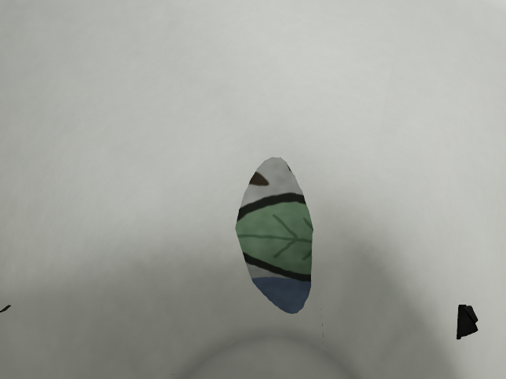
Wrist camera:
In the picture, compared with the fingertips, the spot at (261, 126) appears higher.
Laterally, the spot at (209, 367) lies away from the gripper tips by 16 mm to the left.
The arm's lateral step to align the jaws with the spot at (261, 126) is 1 mm to the right.
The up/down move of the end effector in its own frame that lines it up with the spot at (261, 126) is 35 mm up.
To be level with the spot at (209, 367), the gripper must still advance 45 mm.
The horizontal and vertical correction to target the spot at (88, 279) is 31 mm to the left and 7 mm up.
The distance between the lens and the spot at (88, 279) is 92 mm.
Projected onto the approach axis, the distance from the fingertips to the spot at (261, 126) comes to 24 mm.
